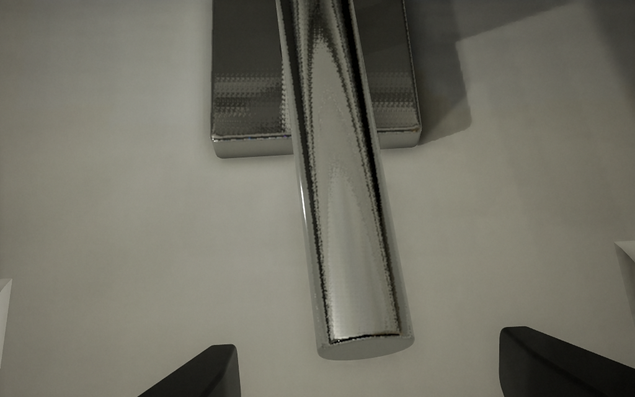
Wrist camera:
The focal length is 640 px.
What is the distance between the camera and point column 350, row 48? 137 mm
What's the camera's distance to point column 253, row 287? 183 mm
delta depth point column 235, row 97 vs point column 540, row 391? 106 mm
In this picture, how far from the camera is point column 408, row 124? 192 mm
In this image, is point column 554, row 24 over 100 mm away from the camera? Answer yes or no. Yes
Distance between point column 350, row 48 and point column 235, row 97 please 66 mm
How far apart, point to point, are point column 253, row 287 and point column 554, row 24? 134 mm
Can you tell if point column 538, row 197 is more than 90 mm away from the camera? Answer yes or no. Yes
